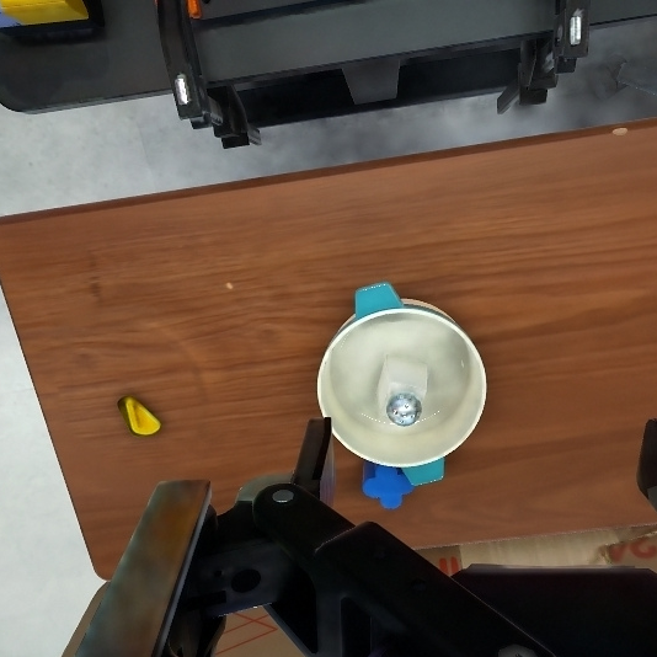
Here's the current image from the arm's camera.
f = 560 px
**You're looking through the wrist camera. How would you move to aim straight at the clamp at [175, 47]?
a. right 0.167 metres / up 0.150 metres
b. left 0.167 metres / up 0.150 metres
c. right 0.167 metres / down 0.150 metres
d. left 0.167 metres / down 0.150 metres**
b

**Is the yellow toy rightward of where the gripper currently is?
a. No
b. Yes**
a

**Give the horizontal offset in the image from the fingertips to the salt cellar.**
Left 0.019 metres.

